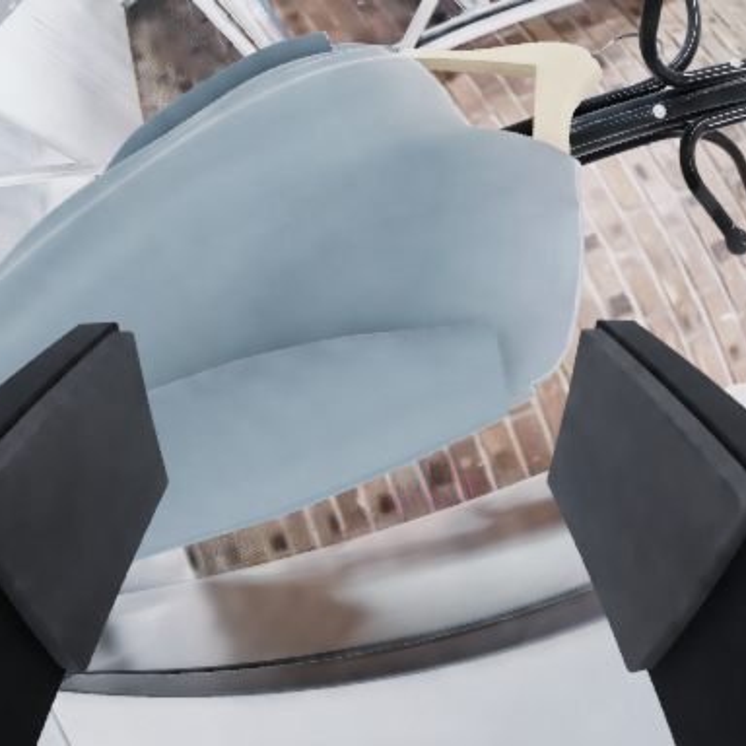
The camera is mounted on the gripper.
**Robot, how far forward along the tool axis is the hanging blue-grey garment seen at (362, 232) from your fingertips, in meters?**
0.155 m from the fingertips.

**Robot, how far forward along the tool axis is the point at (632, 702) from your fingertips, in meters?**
0.023 m from the fingertips.

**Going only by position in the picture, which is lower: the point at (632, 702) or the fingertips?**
In the picture, the point at (632, 702) appears lower than the fingertips.

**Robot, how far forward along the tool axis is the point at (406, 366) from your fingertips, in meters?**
0.083 m from the fingertips.

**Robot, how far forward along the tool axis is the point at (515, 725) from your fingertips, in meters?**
0.032 m from the fingertips.

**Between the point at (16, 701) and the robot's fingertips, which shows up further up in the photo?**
In the photo, the robot's fingertips appear further up.

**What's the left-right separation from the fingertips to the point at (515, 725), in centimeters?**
Estimate: 8.5 cm right.

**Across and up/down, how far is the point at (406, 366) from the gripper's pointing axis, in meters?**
The gripper should go 0.017 m right and 0.033 m down.

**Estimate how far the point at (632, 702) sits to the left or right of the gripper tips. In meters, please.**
Close to 0.141 m right.

